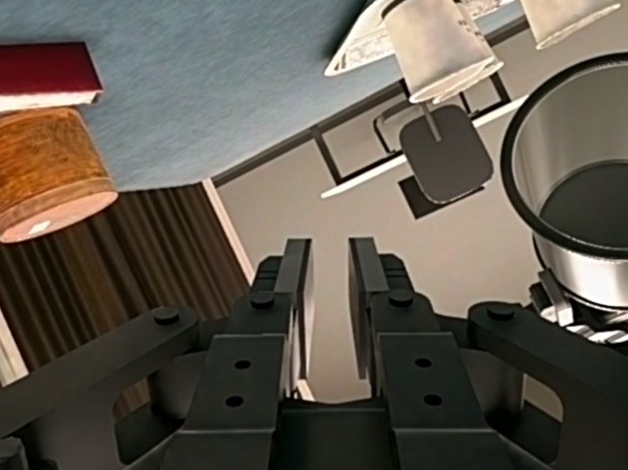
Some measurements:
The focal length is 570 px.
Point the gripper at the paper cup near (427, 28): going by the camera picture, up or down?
up

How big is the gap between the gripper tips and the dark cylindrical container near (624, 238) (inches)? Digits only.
8

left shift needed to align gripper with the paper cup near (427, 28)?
no

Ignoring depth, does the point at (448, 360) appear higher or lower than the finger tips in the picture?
lower

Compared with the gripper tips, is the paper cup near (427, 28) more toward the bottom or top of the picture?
top

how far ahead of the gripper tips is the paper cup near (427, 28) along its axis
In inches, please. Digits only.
13

